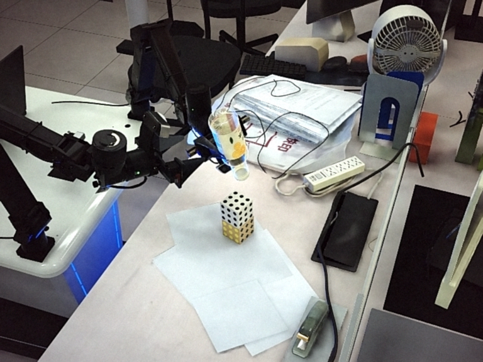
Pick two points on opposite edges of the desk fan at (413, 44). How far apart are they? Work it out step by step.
Physical span: about 22.7 cm
Edges: (371, 35), (445, 52)
Span in the image = sqrt((445 - 371)^2 + (52 - 35)^2) = 76 px
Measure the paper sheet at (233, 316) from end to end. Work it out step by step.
Physical span: about 16.0 cm
Edges: (204, 326), (272, 304)
Span in the image = sqrt((272 - 204)^2 + (326 - 304)^2) = 71 px
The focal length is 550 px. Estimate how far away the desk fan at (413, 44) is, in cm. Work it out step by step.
Depth = focal length * physical span / span in the image = 550 * 22.7 / 76 = 164.3 cm
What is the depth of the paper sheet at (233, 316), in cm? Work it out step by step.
Depth = focal length * physical span / span in the image = 550 * 16.0 / 71 = 123.9 cm
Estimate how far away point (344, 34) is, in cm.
211.3
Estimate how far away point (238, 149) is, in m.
1.203
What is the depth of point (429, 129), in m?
1.584
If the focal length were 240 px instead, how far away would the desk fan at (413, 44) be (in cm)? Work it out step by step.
Depth = focal length * physical span / span in the image = 240 * 22.7 / 76 = 71.7 cm
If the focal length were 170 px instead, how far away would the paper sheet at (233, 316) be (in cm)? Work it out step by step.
Depth = focal length * physical span / span in the image = 170 * 16.0 / 71 = 38.3 cm
